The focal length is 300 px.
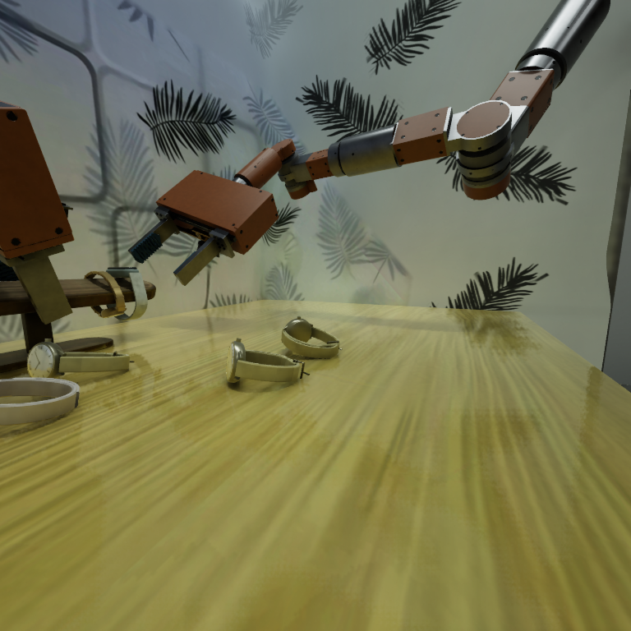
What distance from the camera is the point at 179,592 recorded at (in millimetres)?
84

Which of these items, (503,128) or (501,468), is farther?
(503,128)

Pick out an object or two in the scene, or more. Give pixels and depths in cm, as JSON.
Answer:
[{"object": "light grey band watch", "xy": [136, 291], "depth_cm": 36.7}, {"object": "white band watch", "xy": [22, 413], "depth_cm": 16.7}, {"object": "gold watch", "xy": [122, 308], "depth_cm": 35.0}, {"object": "beige band watch", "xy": [39, 358], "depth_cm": 23.4}]

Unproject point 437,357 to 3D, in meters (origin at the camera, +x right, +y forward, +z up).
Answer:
(0.121, 0.301, -0.042)

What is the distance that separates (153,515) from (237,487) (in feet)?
0.100

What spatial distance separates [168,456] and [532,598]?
0.471 feet

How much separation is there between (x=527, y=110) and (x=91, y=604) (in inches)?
22.21

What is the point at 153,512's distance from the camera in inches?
4.41

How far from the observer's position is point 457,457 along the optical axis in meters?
0.144

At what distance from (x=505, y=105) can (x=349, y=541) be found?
480 mm

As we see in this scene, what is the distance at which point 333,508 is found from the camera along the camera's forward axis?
0.113 m

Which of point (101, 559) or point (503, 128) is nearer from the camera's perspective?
point (101, 559)

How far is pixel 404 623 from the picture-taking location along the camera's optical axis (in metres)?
0.077

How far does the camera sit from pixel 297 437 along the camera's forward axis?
0.161m

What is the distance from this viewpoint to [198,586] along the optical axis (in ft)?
0.282

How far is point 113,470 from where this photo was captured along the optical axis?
5.32 inches

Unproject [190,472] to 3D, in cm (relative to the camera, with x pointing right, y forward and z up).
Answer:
(-5.5, 13.4, -6.9)

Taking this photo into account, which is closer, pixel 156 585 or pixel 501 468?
pixel 156 585
